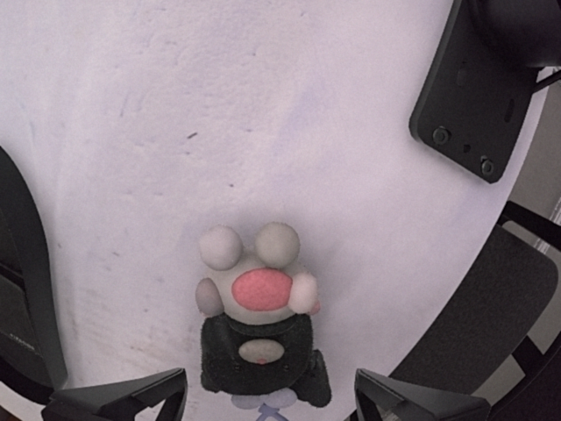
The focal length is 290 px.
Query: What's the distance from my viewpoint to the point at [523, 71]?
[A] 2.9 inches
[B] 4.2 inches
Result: B
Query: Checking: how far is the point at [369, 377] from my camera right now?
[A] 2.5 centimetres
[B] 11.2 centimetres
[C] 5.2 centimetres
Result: B
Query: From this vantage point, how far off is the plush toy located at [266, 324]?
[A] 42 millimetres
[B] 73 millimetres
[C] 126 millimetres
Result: C
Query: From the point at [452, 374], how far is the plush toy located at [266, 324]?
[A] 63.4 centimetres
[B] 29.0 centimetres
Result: A
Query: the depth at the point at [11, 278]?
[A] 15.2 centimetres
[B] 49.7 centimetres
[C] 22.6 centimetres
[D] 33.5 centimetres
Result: A
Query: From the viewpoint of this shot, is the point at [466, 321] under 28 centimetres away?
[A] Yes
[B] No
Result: B
